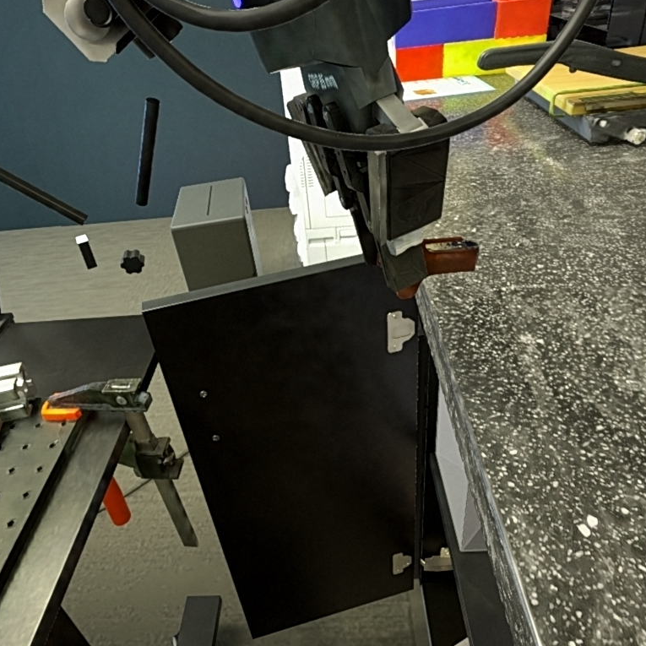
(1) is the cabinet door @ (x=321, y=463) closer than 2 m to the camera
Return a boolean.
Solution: True
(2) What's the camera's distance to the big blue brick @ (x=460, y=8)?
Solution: 0.988 m.
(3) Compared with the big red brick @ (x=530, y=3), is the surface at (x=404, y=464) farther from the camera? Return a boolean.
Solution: False
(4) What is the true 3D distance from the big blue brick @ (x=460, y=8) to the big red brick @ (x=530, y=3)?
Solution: 0.128 m.
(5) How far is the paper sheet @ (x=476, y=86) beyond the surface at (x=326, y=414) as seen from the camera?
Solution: 0.297 m.
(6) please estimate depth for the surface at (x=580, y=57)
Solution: 0.613 m.
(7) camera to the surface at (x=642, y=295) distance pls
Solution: 0.409 m.
